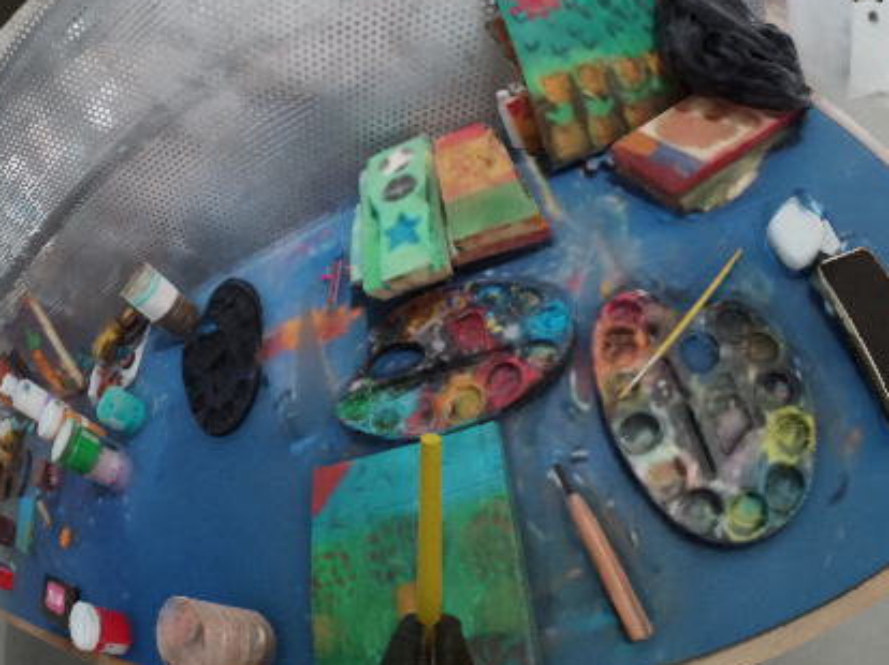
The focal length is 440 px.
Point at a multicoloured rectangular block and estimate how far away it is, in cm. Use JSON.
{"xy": [471, 170], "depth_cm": 45.0}
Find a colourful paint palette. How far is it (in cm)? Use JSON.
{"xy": [464, 378], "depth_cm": 35.2}
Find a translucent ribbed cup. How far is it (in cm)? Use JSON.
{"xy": [220, 651], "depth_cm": 23.7}
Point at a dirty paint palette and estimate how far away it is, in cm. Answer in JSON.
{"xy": [763, 449], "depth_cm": 22.3}
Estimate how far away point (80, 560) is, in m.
0.45
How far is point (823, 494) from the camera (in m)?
0.19
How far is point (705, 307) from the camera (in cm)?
29.2
